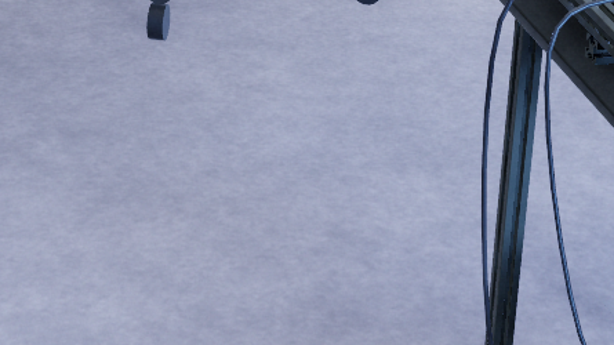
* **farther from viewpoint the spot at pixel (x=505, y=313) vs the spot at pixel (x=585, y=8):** the spot at pixel (x=505, y=313)
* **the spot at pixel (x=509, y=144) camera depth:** 1.70 metres
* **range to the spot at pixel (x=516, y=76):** 1.67 metres
